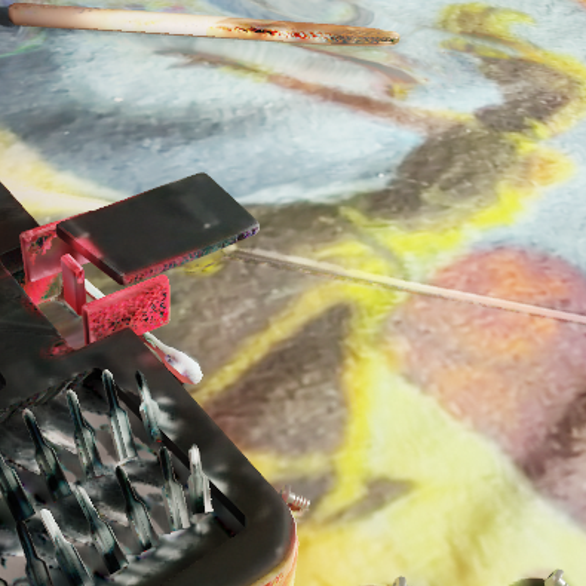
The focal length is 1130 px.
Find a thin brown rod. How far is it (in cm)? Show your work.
Location: (89, 15)
Edges: (9, 13), (400, 38)
Span in pixels = sqrt((400 - 9)^2 + (38 - 13)^2) = 392 px
True span ≈ 12.2 cm
Distance = focal length * true span / span in pixels = 1130 * 12.2 / 392 = 35.2 cm
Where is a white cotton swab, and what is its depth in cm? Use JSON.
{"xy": [169, 359], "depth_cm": 25.7}
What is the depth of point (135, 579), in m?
0.202
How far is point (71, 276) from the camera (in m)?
0.238
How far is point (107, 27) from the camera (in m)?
0.351
